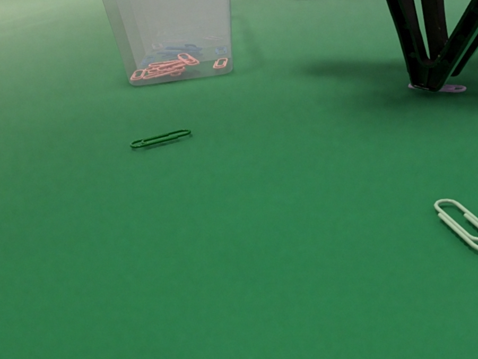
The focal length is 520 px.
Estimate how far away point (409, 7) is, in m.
0.234
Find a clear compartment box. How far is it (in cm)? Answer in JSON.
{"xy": [165, 23], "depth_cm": 31.7}
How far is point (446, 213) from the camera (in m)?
0.145
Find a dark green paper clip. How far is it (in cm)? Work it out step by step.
Pixel: (150, 138)
Endpoints: (129, 146), (190, 131)
Span in the image = √((190 - 129)² + (146 - 131)²) = 63 px
Physical span ≈ 2.8 cm
Depth = focal length × physical span / span in the image = 520 × 2.8 / 63 = 23.1 cm
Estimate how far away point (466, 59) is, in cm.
25.4
